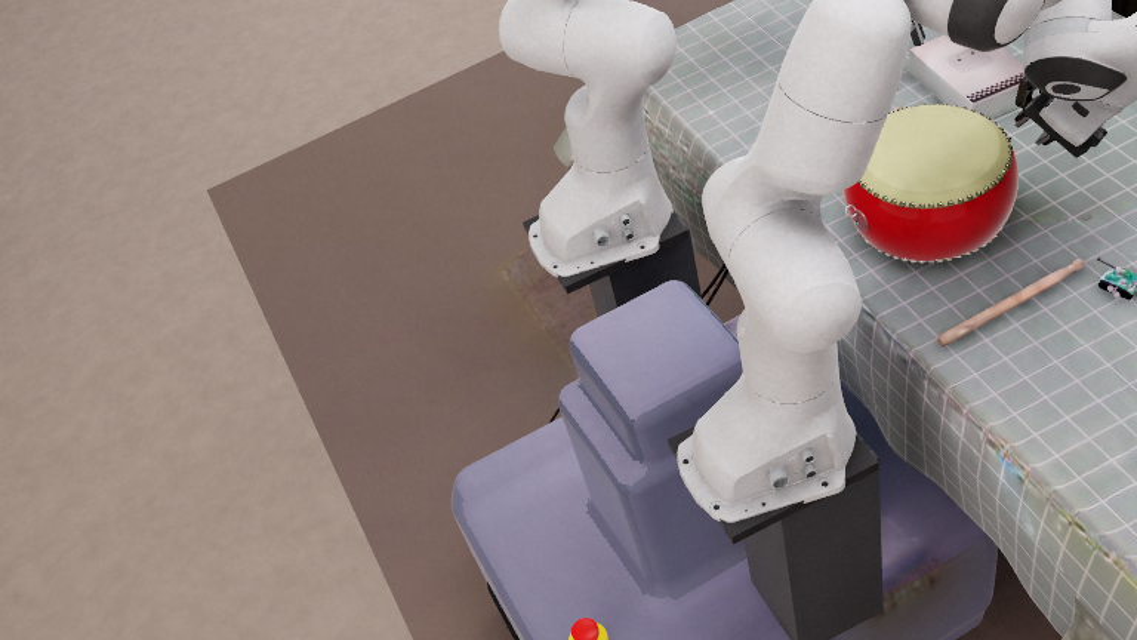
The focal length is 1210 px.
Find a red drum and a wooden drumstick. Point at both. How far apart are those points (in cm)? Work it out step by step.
Red drum: pixel (945, 187), depth ≈ 158.6 cm
Wooden drumstick: pixel (997, 307), depth ≈ 158.1 cm
Offset across the image ≈ 17.1 cm
Depth offset = 158.6 − 158.1 = 0.5 cm
Total distance = √(offset across the image² + depth offset²) = √(17.1² + 0.5²) = 17.1 cm
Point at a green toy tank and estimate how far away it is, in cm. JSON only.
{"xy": [1119, 276], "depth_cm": 155.9}
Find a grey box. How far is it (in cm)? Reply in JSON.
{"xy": [917, 68], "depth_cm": 193.0}
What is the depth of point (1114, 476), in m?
1.40
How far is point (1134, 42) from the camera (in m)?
1.35
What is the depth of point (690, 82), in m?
2.06
